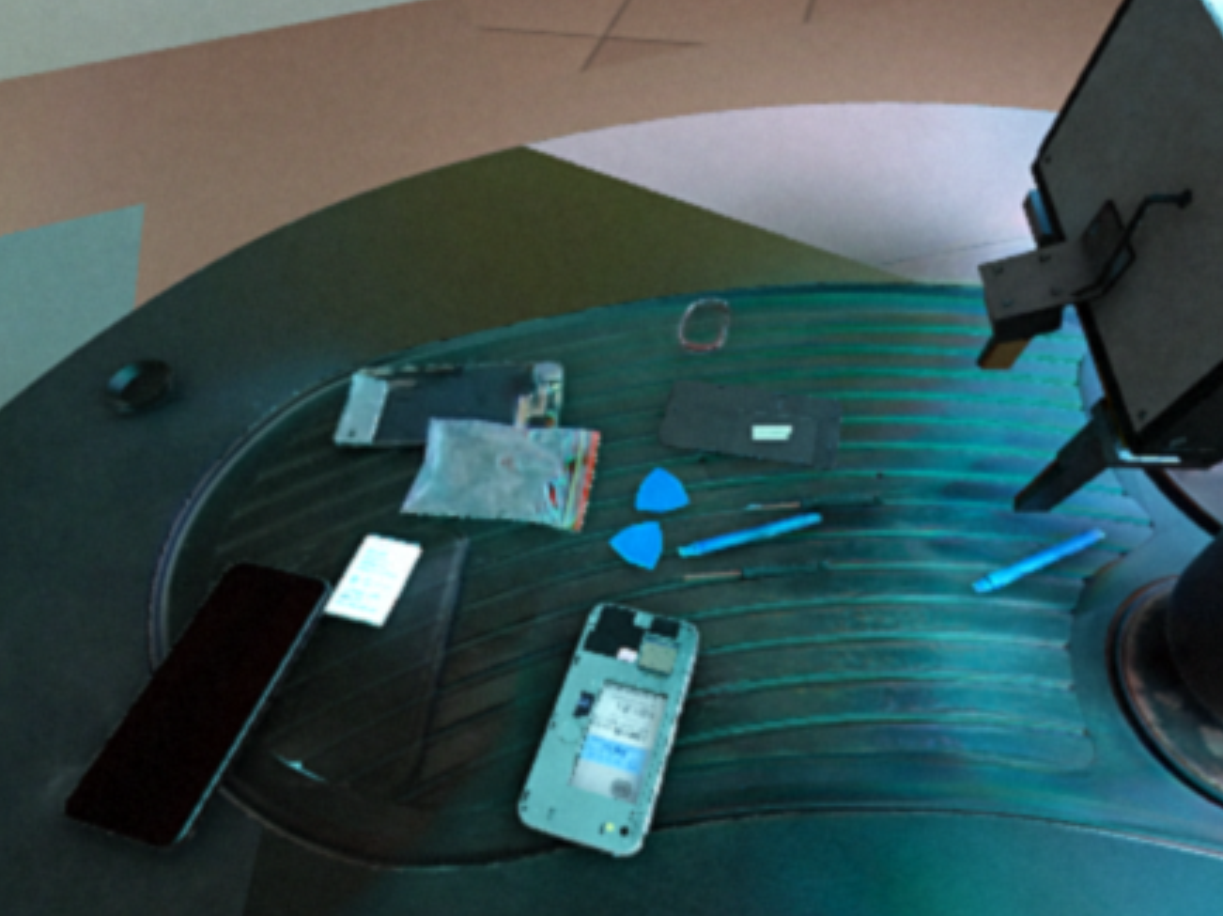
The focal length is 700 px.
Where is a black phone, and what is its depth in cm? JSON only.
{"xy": [145, 776], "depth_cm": 33.0}
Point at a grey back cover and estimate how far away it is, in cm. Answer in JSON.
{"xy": [728, 421], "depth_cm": 44.5}
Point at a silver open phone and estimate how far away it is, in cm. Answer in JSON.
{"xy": [635, 717], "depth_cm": 33.9}
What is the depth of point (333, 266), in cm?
54.9
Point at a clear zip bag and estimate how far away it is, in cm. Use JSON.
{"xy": [539, 466], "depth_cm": 42.4}
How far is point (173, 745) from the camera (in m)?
0.338
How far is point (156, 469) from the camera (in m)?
0.444
